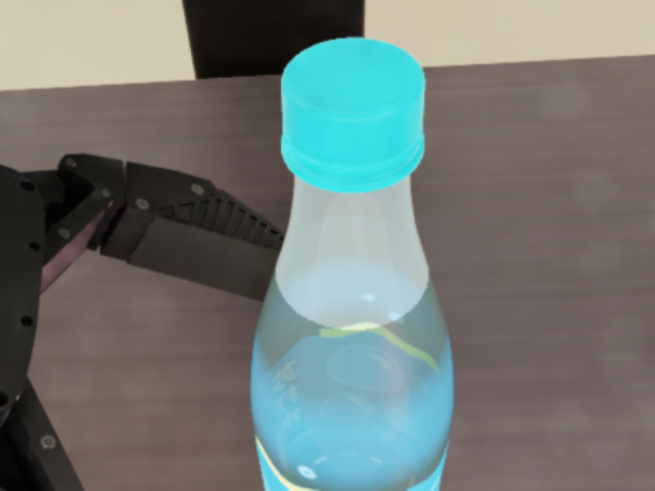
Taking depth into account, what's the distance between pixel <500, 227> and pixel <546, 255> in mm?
33 millimetres

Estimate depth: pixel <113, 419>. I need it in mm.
358 millimetres

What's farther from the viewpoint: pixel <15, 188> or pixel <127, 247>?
Pixel <127, 247>

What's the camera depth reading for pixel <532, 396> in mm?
364 millimetres

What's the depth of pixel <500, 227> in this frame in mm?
443 millimetres

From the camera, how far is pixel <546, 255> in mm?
427 millimetres

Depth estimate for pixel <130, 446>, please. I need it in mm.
347 millimetres

